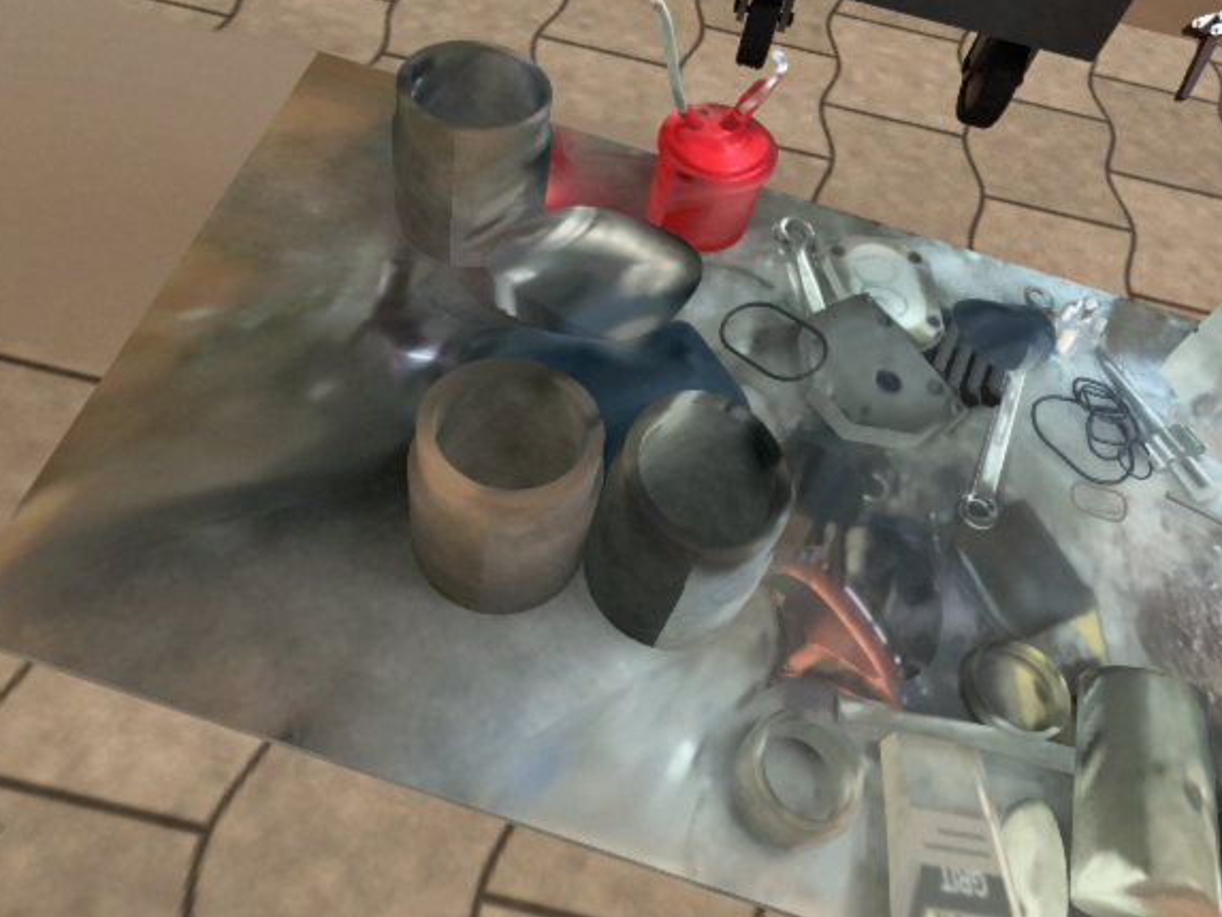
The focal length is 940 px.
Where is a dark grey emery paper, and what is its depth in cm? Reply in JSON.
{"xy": [1016, 568], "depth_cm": 67.4}
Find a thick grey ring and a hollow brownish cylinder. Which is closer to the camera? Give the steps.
Thick grey ring: at (773, 815), depth ≈ 52.9 cm
Hollow brownish cylinder: at (478, 451), depth ≈ 62.1 cm
Depths: 52.9 < 62.1
Closer to the camera: thick grey ring
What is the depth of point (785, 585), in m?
0.642
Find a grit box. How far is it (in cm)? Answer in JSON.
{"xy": [933, 862], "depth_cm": 51.2}
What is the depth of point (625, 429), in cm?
66.5
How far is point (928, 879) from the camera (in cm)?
50.4
